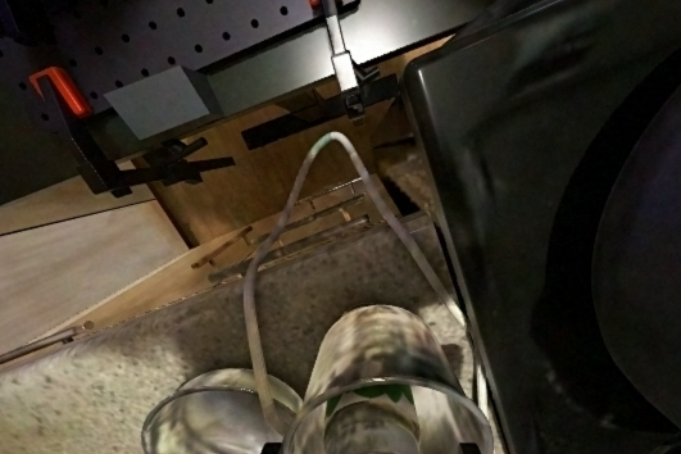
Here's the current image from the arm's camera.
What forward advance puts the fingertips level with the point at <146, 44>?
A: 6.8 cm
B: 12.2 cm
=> B: 12.2 cm
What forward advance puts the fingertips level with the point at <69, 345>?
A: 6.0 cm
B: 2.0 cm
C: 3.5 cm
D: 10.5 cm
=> D: 10.5 cm
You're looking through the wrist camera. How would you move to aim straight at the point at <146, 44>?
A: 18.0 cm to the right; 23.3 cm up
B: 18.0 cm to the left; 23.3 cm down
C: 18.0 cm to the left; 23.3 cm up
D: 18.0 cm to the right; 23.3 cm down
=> C: 18.0 cm to the left; 23.3 cm up
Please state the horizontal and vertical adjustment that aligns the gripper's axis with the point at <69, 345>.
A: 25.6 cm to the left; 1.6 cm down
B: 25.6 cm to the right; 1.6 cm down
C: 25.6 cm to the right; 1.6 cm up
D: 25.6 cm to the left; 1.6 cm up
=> A: 25.6 cm to the left; 1.6 cm down
